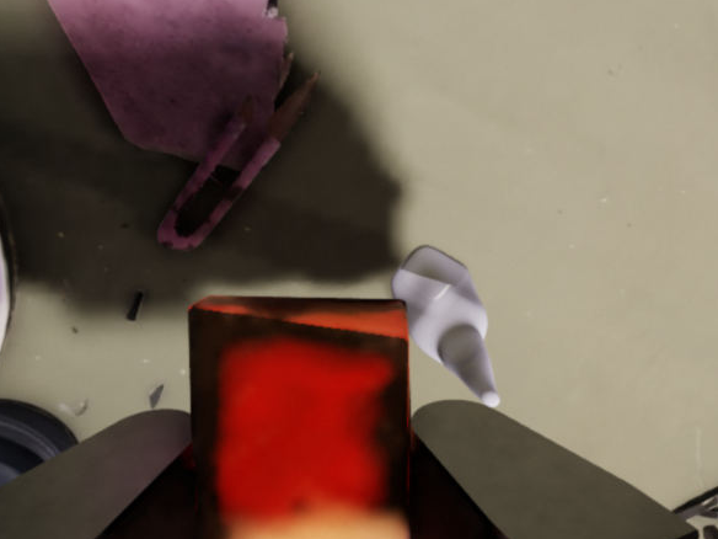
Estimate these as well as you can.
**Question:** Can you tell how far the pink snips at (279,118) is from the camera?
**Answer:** 0.24 meters

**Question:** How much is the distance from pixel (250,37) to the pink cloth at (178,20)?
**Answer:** 0.03 meters

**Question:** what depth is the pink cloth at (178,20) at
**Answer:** 0.22 meters

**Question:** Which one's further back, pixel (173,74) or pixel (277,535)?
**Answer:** Pixel (173,74)

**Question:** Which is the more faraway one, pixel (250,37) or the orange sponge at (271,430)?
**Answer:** Pixel (250,37)

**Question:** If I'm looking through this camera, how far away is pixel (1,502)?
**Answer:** 0.10 meters

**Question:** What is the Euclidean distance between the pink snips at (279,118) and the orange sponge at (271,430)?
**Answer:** 0.16 meters

